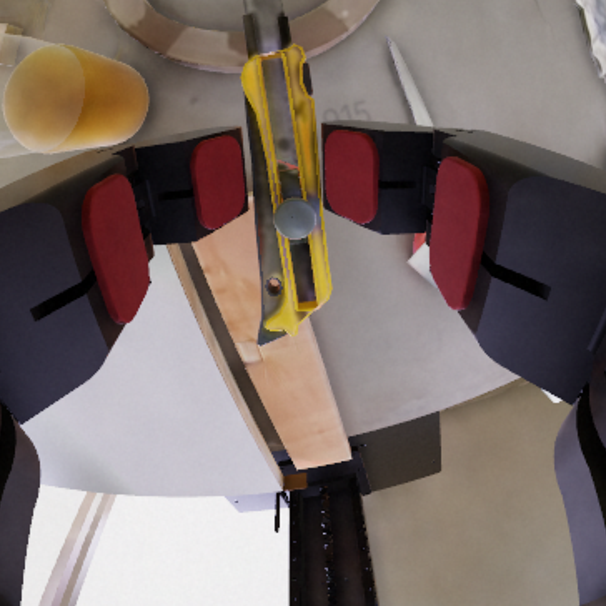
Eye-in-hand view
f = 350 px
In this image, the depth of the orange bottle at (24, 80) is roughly 79 mm.
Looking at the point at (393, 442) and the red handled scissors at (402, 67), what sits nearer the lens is the red handled scissors at (402, 67).
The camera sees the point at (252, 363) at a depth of 274 mm.
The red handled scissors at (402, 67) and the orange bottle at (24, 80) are 215 mm apart.
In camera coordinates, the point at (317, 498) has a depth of 647 mm.
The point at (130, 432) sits 309 mm from the camera.
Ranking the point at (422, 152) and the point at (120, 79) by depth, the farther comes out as the point at (120, 79).
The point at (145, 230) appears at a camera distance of 117 mm.
